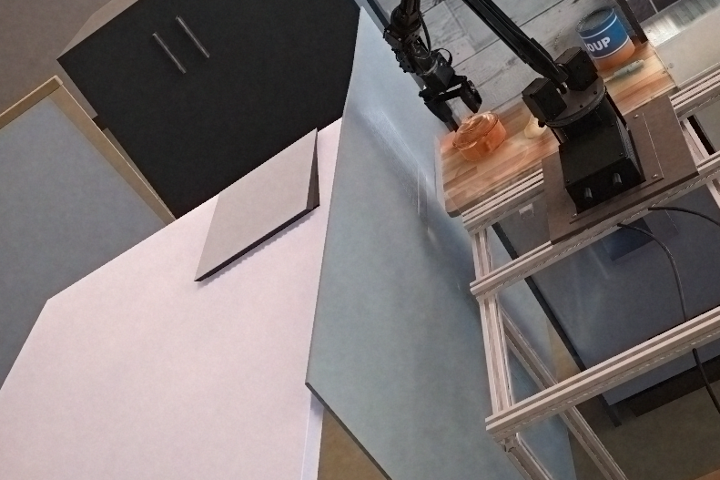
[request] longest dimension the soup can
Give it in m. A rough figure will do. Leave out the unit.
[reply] 0.1
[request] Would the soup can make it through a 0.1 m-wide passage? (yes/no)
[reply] Yes
